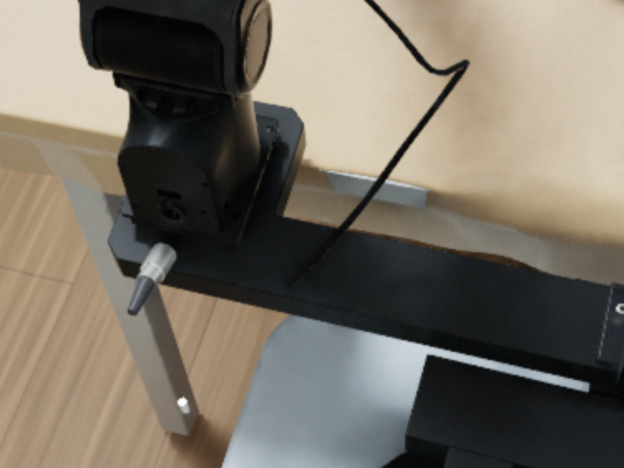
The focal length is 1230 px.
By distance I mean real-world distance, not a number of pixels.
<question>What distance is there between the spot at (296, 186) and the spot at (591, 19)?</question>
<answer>25.7 centimetres.</answer>
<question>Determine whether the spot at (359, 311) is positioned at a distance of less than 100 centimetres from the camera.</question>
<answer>Yes.</answer>
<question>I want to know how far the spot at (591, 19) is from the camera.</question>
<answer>92.1 centimetres.</answer>
